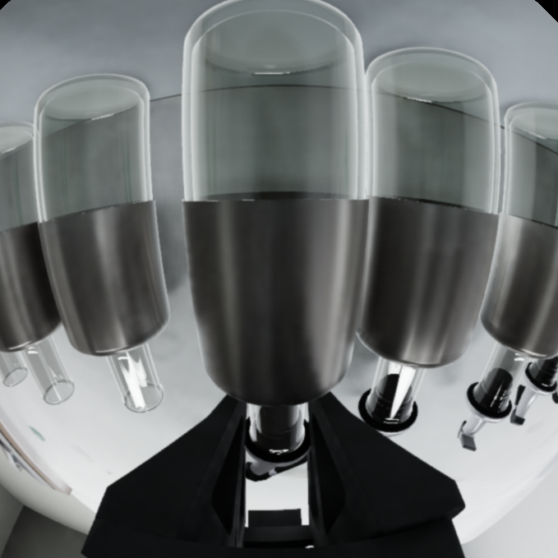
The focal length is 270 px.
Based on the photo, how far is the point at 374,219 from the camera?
0.085m

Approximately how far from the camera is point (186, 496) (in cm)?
3.8

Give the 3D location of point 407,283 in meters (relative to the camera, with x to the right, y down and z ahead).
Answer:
(0.040, 0.001, 0.078)

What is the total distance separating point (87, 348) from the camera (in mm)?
86

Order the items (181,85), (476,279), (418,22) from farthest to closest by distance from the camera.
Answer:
(181,85) → (476,279) → (418,22)

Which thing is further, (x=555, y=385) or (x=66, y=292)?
(x=555, y=385)

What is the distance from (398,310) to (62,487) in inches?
26.93

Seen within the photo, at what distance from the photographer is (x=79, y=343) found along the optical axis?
0.282 feet

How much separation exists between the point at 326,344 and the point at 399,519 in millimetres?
45

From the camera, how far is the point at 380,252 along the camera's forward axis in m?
0.084

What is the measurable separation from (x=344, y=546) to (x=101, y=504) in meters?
0.046

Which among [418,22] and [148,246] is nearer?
[418,22]

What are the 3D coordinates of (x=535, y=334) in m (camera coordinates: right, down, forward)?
(0.109, 0.021, 0.076)

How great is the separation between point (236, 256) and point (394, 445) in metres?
0.057

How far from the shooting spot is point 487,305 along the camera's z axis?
10.3 cm

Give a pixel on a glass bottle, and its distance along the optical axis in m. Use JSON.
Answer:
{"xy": [288, 177], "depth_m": 0.051}

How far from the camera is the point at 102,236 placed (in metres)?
0.078

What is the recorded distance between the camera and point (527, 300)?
3.08 inches
